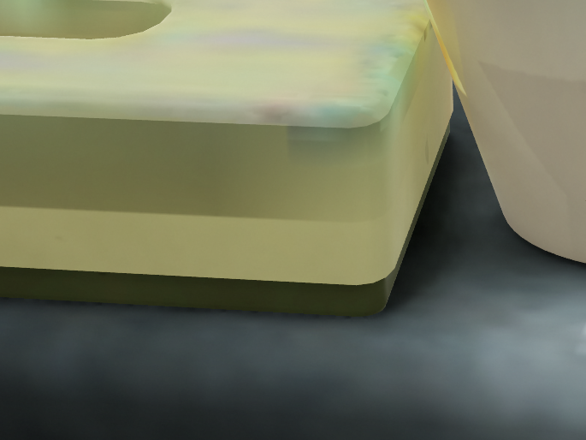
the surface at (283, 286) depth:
14.8 inches
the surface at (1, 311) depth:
15.1 inches
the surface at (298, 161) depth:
14.4 inches
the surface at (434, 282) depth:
15.2 inches
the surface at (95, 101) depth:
14.7 inches
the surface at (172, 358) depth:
14.6 inches
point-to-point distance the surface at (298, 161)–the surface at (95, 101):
1.2 inches
